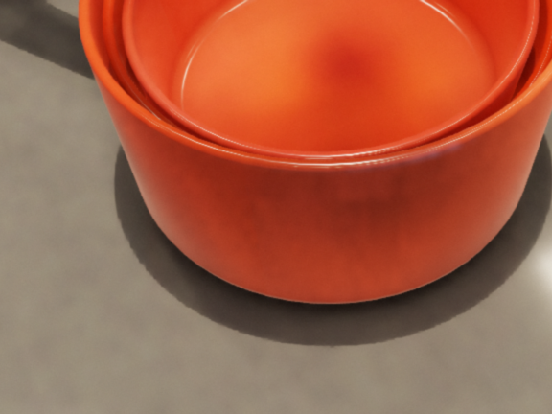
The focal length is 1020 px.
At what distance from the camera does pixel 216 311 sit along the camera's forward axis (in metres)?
0.202

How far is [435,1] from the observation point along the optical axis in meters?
0.223

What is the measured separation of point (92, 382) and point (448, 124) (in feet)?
0.270

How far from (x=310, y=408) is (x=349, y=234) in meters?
0.035

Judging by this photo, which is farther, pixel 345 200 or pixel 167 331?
pixel 167 331

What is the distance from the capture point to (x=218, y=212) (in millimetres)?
180

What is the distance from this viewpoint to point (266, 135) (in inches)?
8.09

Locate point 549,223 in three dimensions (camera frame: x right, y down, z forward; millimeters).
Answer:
(56, 3, 210)

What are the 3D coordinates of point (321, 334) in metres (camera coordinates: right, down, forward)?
(0.009, 0.025, 0.197)

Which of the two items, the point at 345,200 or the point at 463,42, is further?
the point at 463,42

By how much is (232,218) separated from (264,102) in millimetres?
40

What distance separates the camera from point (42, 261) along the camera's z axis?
0.212 meters

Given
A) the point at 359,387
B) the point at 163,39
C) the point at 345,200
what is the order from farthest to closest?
the point at 163,39
the point at 359,387
the point at 345,200

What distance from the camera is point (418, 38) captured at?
0.218 metres

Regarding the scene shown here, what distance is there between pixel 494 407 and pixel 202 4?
0.341ft

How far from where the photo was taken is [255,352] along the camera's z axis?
19.5 centimetres

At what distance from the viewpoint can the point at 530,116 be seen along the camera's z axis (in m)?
0.173
